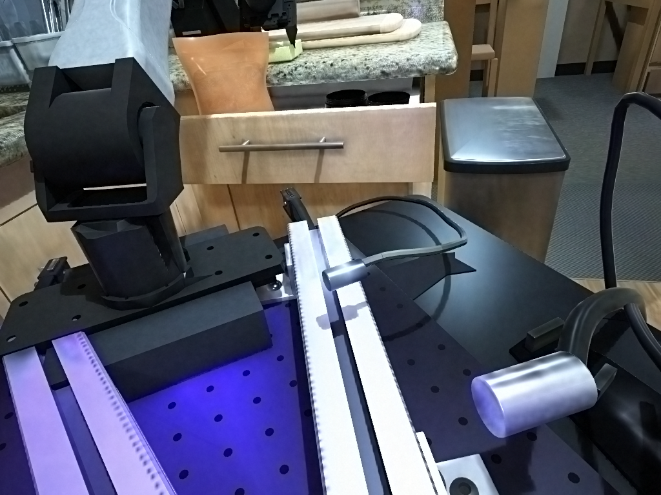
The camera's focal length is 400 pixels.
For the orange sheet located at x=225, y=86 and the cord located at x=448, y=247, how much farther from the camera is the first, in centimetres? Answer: approximately 40.9 cm
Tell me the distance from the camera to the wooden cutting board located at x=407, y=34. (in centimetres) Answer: approximately 82.6 cm
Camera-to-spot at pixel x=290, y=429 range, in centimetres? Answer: approximately 24.1 cm
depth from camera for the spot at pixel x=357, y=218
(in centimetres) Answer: approximately 47.2 cm
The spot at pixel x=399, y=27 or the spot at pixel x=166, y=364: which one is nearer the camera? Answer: the spot at pixel x=166, y=364
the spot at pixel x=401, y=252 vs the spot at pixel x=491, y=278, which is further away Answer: the spot at pixel x=491, y=278
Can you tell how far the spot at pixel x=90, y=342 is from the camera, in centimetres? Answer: approximately 26.3 cm
